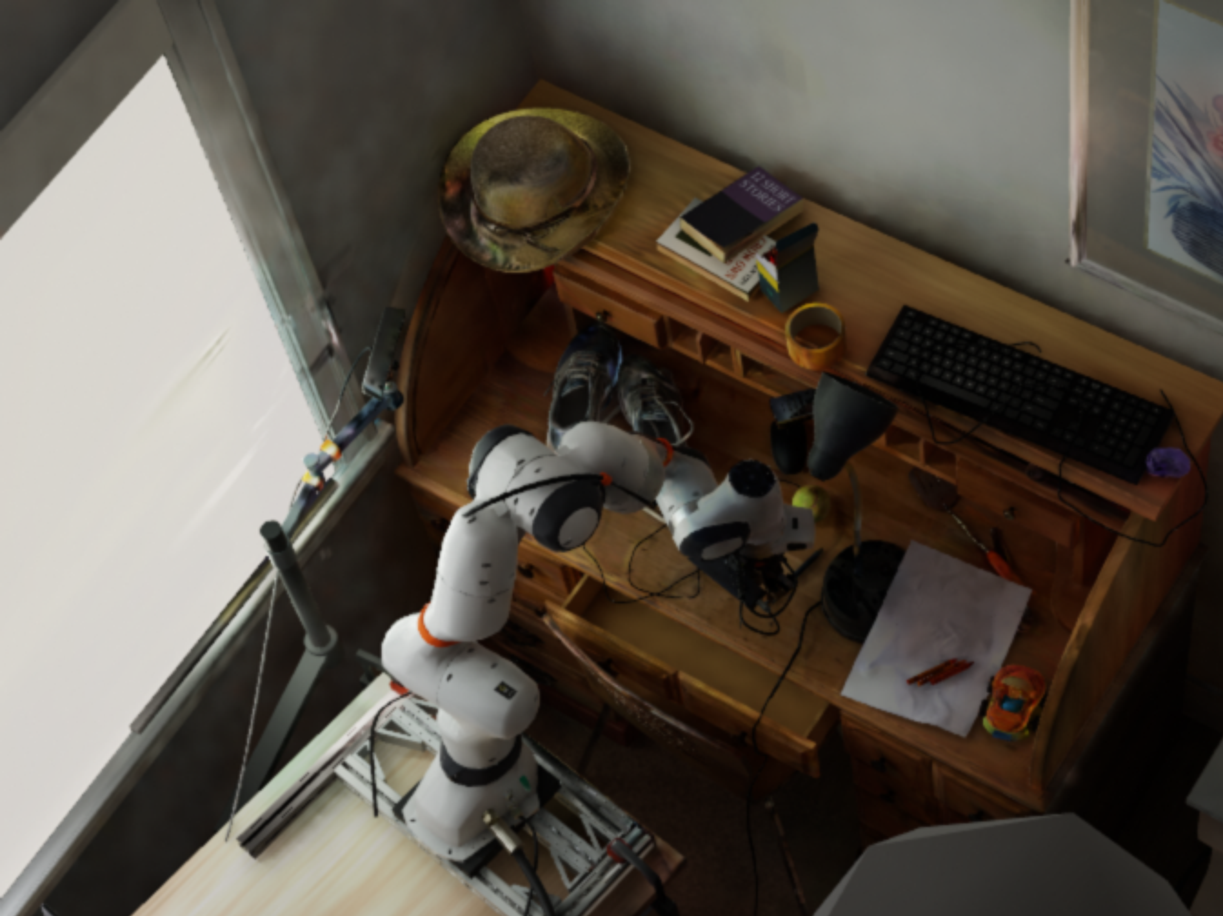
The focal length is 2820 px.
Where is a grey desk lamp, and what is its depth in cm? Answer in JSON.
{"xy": [855, 408], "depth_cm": 412.9}
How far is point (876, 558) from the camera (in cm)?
449.4
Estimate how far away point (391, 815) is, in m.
4.39
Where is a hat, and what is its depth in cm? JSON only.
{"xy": [553, 169], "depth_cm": 438.4}
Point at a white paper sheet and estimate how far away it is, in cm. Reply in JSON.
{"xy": [924, 586], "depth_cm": 447.0}
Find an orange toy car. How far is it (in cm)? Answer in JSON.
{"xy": [1009, 707], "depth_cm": 437.4}
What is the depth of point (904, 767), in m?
4.51
